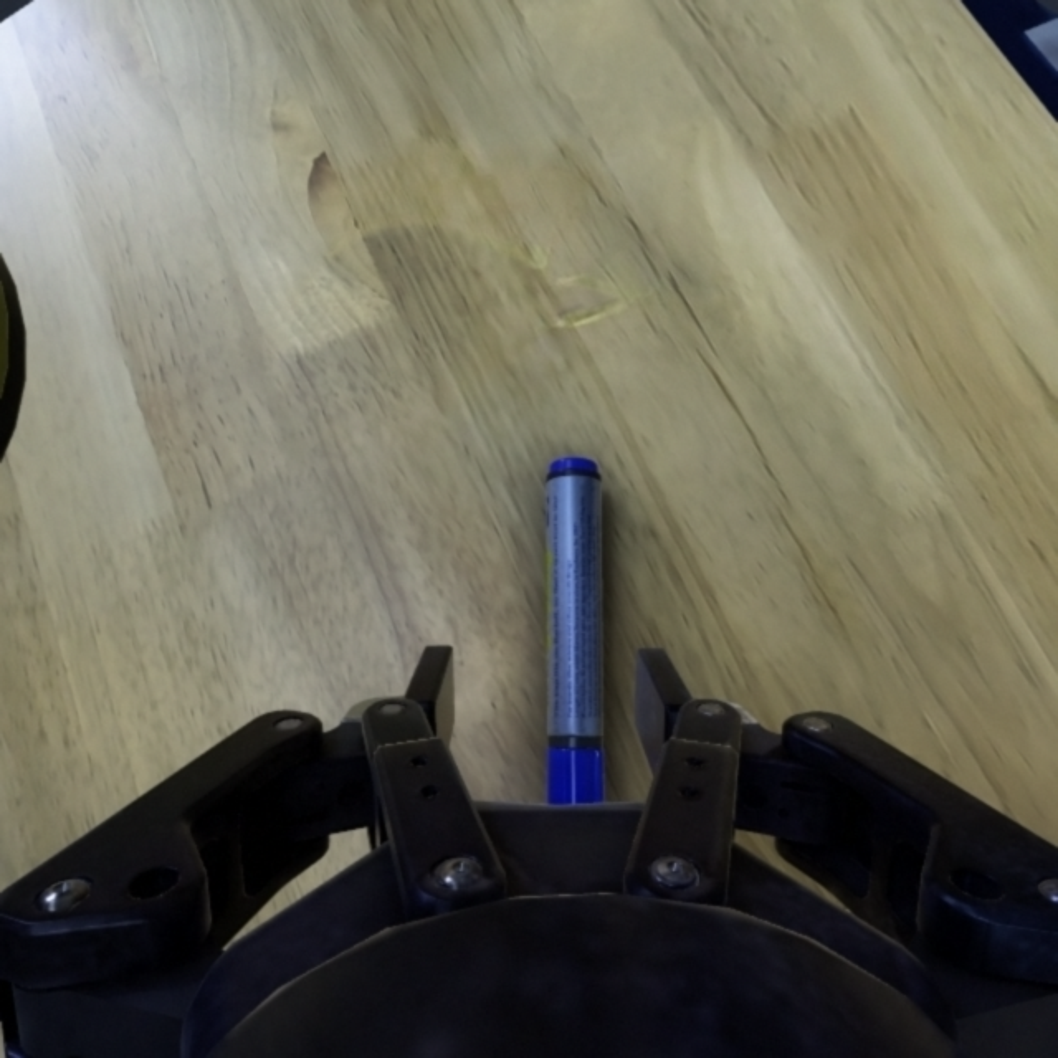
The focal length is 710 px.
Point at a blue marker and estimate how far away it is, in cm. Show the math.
Location: (572, 485)
Edges: (573, 458), (575, 748)
Span in pixels = √((575 − 573)² + (748 − 458)²) = 290 px
Actual span ≈ 9.2 cm
Depth = focal length × actual span / span in pixels = 710 × 9.2 / 290 = 22.5 cm
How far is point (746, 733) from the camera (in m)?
0.14
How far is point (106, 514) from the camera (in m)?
0.25
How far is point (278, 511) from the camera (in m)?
0.25
